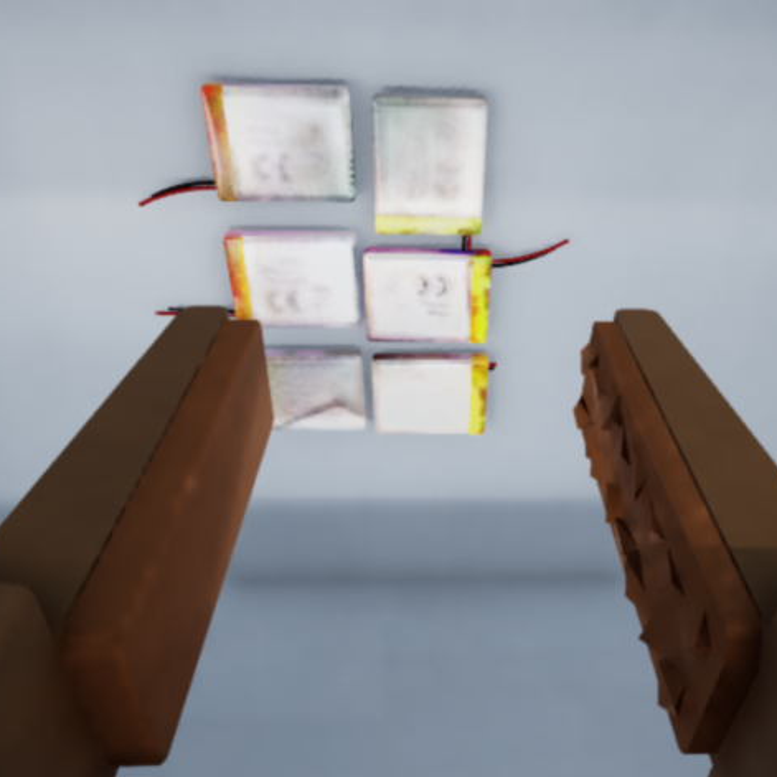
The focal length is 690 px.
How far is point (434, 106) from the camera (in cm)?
12.8
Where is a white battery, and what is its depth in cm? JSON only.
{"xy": [400, 292], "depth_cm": 14.8}
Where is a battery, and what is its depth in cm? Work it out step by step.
Pixel: (287, 289)
Endpoints: (229, 279), (359, 279)
Size in the image = 359 - 229 = 130 px
Actual size ≈ 2.7 cm
Distance = focal length * actual size / size in the image = 690 * 2.7 / 130 = 14.3 cm
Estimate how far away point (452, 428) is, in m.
0.169
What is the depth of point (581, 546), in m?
0.199
